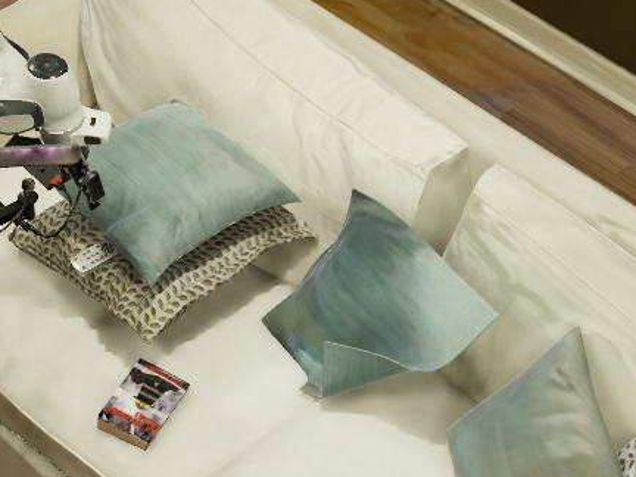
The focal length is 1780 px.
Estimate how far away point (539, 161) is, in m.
3.494
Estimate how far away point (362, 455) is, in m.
3.385
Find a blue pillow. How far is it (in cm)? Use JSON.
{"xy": [548, 461], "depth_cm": 313.3}
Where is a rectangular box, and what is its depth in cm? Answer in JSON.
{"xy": [156, 390], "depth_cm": 340.6}
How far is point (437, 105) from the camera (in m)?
3.589
